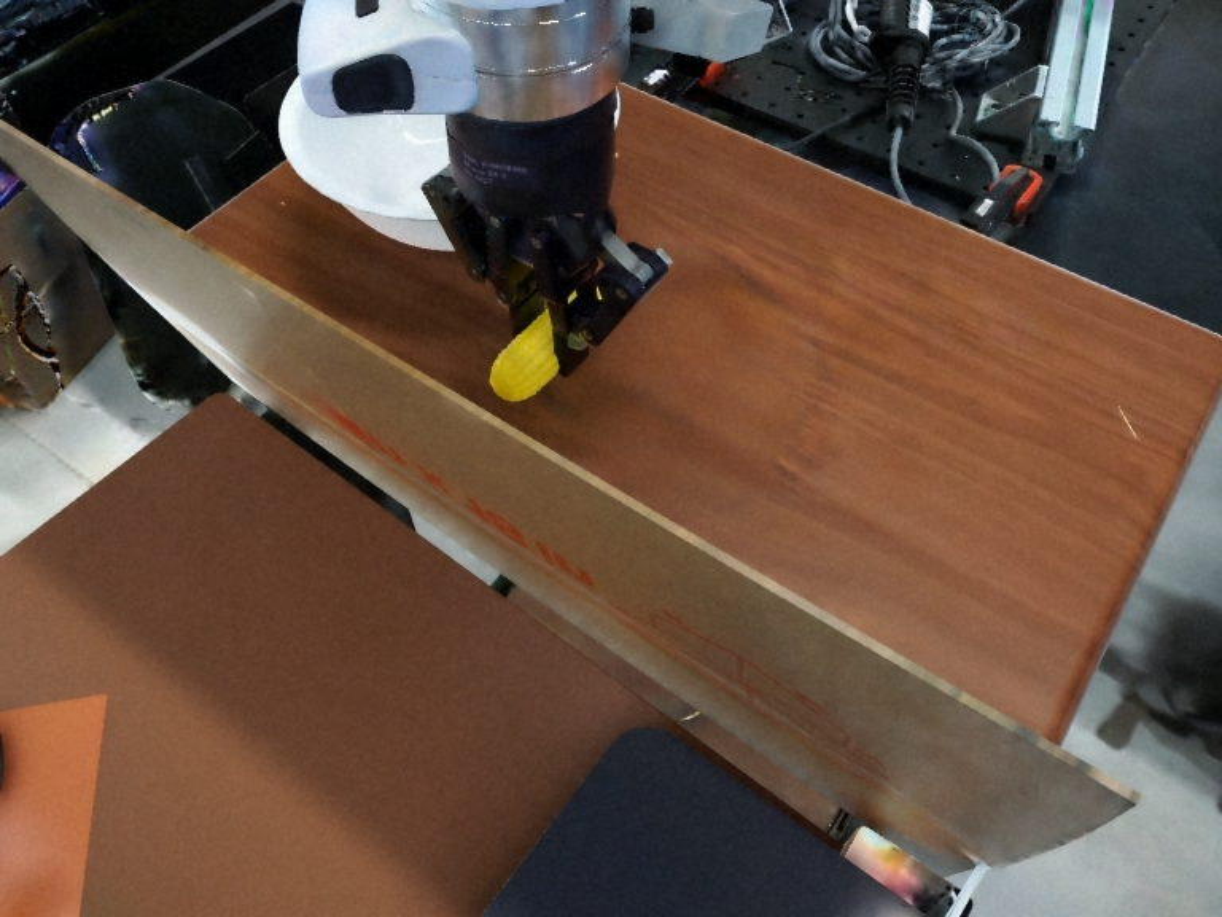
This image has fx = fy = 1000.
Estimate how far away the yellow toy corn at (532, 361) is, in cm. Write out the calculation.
Real size ≈ 2.9 cm
Endpoints: (512, 341), (550, 379)
Apparent size = sqrt((550 - 512)^2 + (379 - 341)^2) = 54 px
Depth = focal length * real size / apparent size = 1000 * 2.9 / 54 = 53.7 cm
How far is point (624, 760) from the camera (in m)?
0.53
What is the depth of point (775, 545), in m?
0.52
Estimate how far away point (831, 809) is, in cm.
113.0
